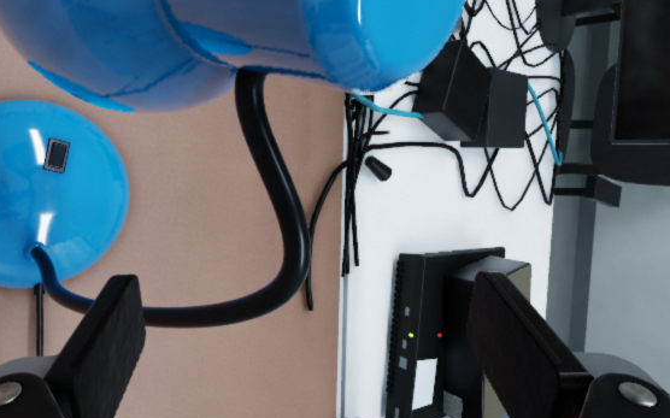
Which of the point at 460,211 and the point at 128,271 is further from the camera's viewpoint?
the point at 460,211

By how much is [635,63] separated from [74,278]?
1005 millimetres

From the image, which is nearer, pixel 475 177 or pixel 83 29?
pixel 83 29

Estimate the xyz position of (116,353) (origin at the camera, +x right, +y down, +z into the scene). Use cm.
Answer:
(-4.8, 3.2, 9.6)

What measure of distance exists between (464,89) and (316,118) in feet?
0.874

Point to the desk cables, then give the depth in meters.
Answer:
(356,142), 0.600 meters

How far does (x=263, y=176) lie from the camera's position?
145mm

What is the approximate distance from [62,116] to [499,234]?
32.62 inches

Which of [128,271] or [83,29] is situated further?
[128,271]

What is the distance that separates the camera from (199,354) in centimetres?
46.8

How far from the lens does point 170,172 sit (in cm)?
42.5

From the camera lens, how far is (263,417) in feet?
1.772

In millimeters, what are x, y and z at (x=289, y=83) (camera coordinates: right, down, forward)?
(-53, -144, 519)

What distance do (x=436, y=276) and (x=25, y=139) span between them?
0.567 meters

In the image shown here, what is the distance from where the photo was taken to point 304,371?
0.582 meters

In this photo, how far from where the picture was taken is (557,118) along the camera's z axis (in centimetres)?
109.5

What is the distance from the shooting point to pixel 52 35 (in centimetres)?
13.1

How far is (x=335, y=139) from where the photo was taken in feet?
1.907
